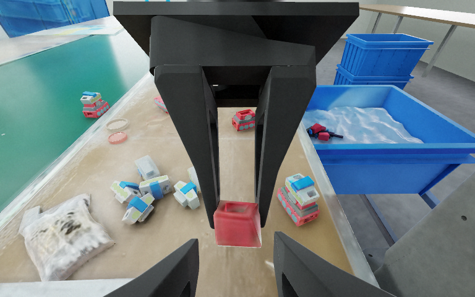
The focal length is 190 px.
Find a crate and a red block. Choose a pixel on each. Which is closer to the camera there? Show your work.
Crate: pixel (394, 161), depth ≈ 54.3 cm
Red block: pixel (239, 227), depth ≈ 8.9 cm
Compare the depths: 8.9 < 54.3
Closer to the camera: red block
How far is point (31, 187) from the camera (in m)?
0.274
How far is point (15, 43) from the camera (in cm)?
100.1
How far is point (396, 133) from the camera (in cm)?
71.6
